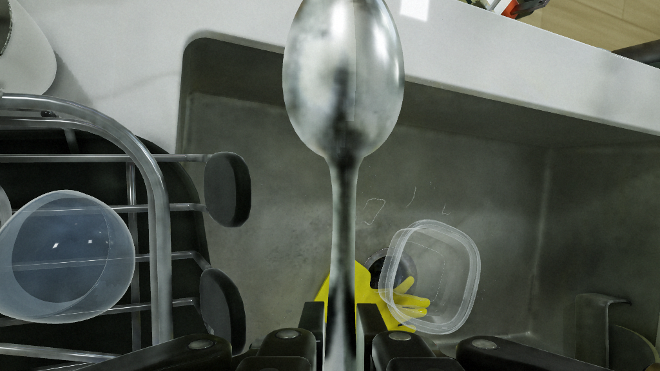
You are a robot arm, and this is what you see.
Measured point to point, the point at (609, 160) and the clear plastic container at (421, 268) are 38.8 centimeters apart.
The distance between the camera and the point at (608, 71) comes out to 46.1 centimeters.
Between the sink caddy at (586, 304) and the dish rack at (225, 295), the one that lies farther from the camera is the sink caddy.
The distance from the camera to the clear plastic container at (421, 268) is 65.5 centimeters.
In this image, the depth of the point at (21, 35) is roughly 17.6 centimeters.
